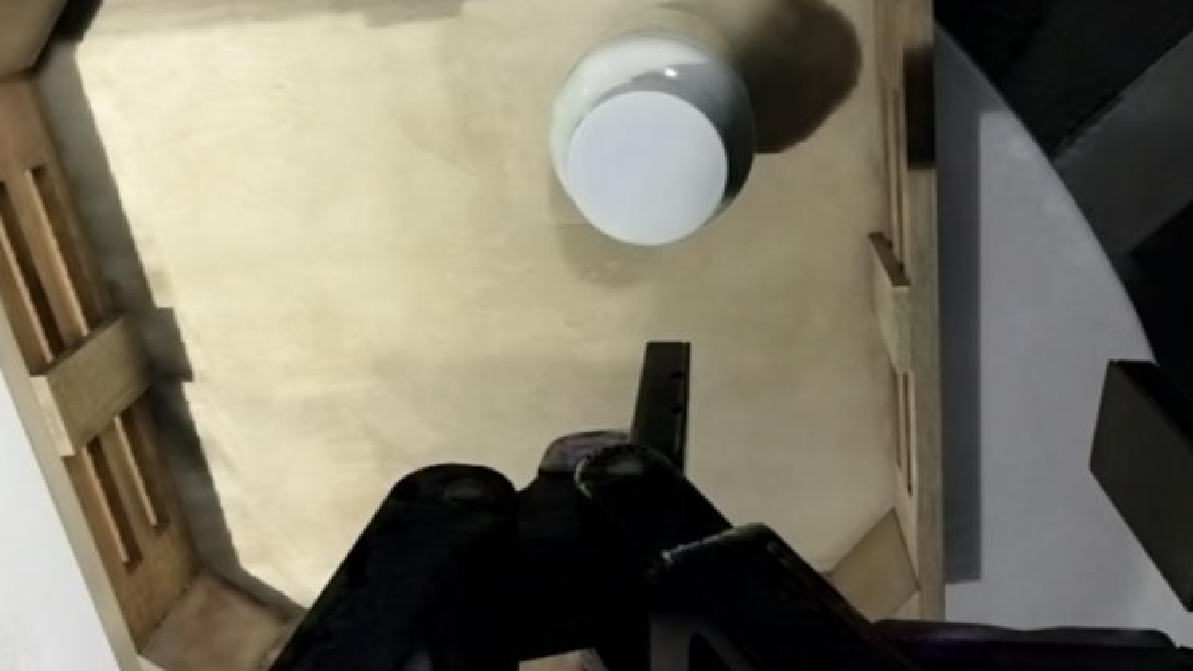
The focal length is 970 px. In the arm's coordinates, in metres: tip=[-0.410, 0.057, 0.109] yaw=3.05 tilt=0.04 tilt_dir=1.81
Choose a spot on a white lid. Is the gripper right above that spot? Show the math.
White lid: pixel (667, 143)
Where the gripper would land: (793, 138)
Offset right in the image ≈ -0.041 m
Offset up in the image ≈ 0.022 m
Image right, in the arm's axes = (cos(yaw), sin(yaw)) = (cos(3.05), sin(3.05)) = (-0.996, 0.091)
Image up, in the arm's axes = (-sin(yaw), cos(yaw)) = (-0.091, -0.996)
Move = offset right × image right + offset up × image up = -0.041 × (-0.996, 0.091) + 0.022 × (-0.091, -0.996) = (0.039, -0.026) m
New position = tip + move = (-0.410, 0.057) + (0.039, -0.026) = (-0.371, 0.031) m
Length of the move = √(0.039² + (-0.026)²) = 0.047 m
Lined up (within 0.02 m)? 0.047 ≥ 0.02, so no
